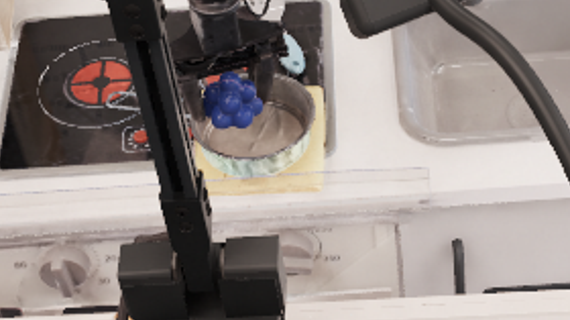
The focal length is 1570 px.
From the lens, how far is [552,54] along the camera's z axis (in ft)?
4.57

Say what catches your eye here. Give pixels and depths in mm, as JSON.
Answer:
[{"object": "blue grapes", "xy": [243, 107], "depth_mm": 1196}, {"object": "oven knob", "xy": [72, 268], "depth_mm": 1262}]

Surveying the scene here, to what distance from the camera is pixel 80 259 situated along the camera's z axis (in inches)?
49.68

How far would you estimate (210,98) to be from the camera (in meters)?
1.20

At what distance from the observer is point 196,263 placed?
97.5 cm

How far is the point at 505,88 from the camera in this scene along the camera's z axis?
1.37 meters

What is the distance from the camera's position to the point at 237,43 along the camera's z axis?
116.3cm

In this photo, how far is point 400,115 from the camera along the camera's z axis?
1.26 metres

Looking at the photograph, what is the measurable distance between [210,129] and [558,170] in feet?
0.92

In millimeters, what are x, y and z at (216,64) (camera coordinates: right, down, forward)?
(-51, -72, 1181)

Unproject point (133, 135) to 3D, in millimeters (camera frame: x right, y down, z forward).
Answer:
(-123, -20, 1279)

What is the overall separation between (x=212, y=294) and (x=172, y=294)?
0.04 metres

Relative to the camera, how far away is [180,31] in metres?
1.36
